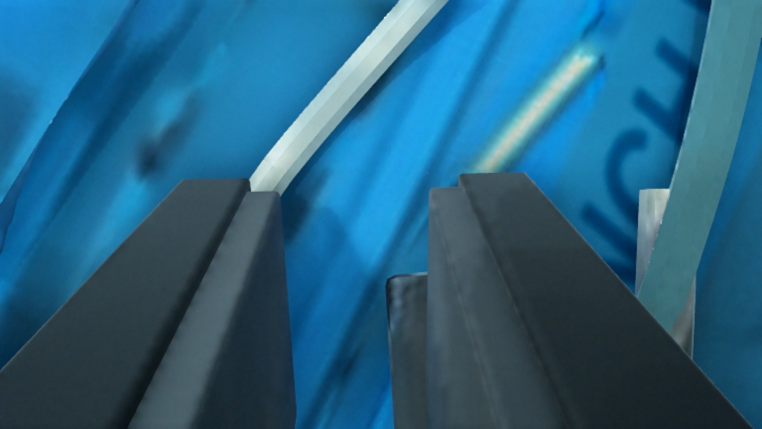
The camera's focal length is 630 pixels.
Question: Identify whether the grey-green cable located at [720, 80] is left or right of the gripper in the image.
A: left
B: right
Answer: B

Question: Break down the path from the hand to the short silvery-white strip located at [653, 206] into its three gripper-frame parts.
A: left 3cm, up 1cm and forward 1cm
B: right 3cm, up 1cm and forward 1cm
Answer: B

Question: whats the distance to point [9, 304] from the gripper fingers
A: 4cm
B: 8cm
C: 2cm
Answer: A

Question: Which way to point [72, 111] from the tool tip, left or right?
A: left
B: right
Answer: A

Question: in gripper-cam coordinates, is the grey-green cable located at [720, 80] an up move or a down move?
A: up
B: down
Answer: A

